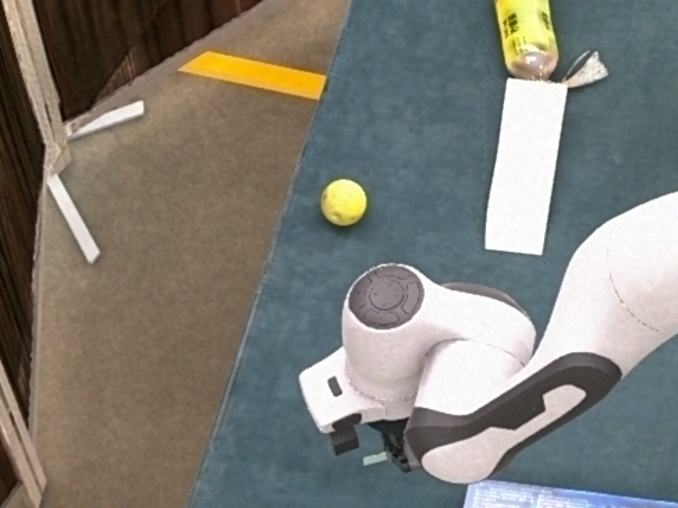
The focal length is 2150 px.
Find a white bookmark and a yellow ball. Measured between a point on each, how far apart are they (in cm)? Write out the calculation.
White bookmark: pixel (511, 227), depth ≈ 247.4 cm
Yellow ball: pixel (351, 203), depth ≈ 245.3 cm
Gap in the image plane ≈ 18.6 cm
Depth gap = 247.4 − 245.3 = 2.1 cm
Straight-line distance = √(gap in the image plane² + depth gap²) = √(18.6² + 2.1²) = 18.7 cm
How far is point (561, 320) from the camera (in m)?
1.827
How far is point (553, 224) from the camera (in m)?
2.482
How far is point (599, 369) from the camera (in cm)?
181.8
